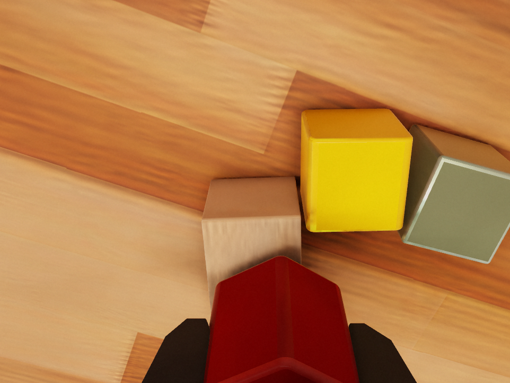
Prompt: In which direction and by how much should the end effector translate sideways to align with the yellow block @ column 356, row 151?
a. left 2 cm
b. right 2 cm
Response: b. right 2 cm

Prompt: In which direction and by how much should the end effector translate sideways to align with the green block @ column 476, row 188?
a. right 6 cm
b. left 6 cm
Response: a. right 6 cm

Prompt: Looking at this wrist-camera photo, should the end effector go up or down to be pointed right at the yellow block @ column 356, row 151?
a. down
b. up
Response: b. up

